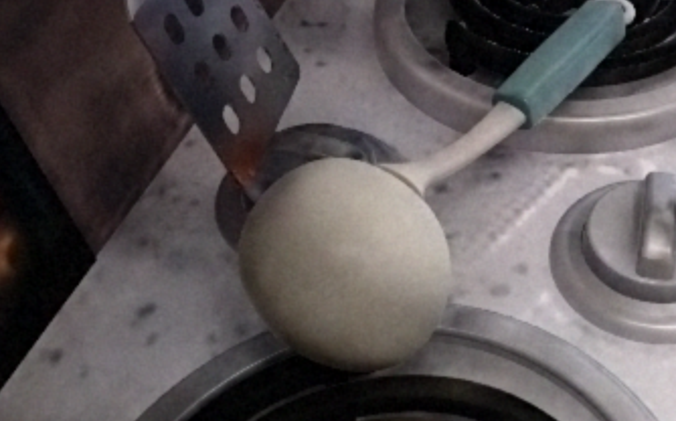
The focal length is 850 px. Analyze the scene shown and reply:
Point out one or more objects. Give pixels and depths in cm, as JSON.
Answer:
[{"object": "teal handled utensil", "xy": [322, 282], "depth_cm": 16.5}]

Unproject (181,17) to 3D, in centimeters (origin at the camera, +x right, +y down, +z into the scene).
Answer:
(-2.7, -3.5, 16.2)

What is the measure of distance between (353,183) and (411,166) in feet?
0.057

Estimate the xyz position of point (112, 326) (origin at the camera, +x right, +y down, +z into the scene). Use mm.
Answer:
(-55, 29, 229)

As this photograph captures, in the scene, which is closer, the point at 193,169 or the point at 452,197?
the point at 452,197

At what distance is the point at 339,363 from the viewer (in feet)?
0.579

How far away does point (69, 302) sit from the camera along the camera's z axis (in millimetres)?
237

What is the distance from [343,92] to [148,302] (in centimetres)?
9.3

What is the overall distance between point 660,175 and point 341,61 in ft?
0.403

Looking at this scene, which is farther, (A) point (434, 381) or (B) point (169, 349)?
(B) point (169, 349)

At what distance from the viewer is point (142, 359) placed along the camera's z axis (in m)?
0.221

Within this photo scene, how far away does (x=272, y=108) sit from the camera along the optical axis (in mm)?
181

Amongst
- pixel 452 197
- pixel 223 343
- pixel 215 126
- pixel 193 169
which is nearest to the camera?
pixel 215 126

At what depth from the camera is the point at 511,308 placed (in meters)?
0.212

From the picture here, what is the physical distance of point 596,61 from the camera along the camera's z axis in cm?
23.3

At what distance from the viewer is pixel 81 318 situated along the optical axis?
233mm

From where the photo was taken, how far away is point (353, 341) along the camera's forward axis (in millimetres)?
169

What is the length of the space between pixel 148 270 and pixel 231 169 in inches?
3.09
